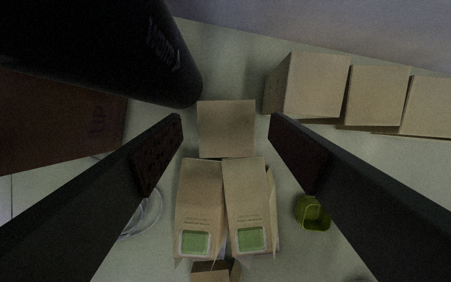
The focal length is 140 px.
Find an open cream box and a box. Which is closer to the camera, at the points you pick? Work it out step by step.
Open cream box: pixel (198, 213), depth ≈ 15.2 cm
Box: pixel (214, 119), depth ≈ 11.6 cm
Comparison: 11.6 < 15.2
Answer: box
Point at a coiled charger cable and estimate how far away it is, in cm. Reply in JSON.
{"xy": [136, 226], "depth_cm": 18.8}
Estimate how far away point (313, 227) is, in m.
0.190
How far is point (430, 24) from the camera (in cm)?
11.7
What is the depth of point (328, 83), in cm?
11.3
